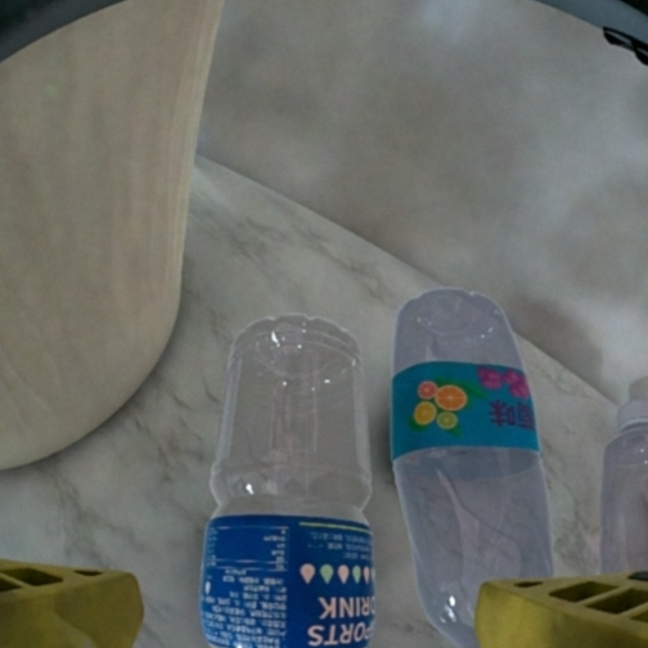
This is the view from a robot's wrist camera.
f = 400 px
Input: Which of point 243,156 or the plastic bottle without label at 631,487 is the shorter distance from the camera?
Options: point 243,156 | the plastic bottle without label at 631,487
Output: the plastic bottle without label at 631,487
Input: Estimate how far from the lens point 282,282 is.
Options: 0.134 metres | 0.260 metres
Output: 0.260 metres
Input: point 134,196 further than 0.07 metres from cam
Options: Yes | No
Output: Yes
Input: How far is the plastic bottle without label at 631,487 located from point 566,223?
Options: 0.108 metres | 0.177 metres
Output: 0.177 metres
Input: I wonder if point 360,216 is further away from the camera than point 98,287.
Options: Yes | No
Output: Yes
